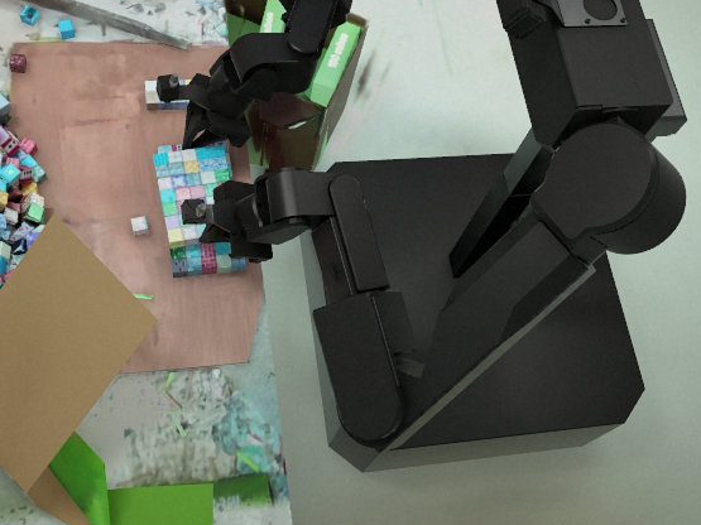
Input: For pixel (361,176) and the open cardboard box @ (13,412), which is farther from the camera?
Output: pixel (361,176)
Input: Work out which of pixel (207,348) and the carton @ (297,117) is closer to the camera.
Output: pixel (207,348)
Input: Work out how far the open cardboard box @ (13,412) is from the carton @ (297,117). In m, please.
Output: 0.88
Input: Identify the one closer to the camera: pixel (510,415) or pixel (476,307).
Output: pixel (476,307)
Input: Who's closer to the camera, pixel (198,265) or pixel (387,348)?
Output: pixel (387,348)
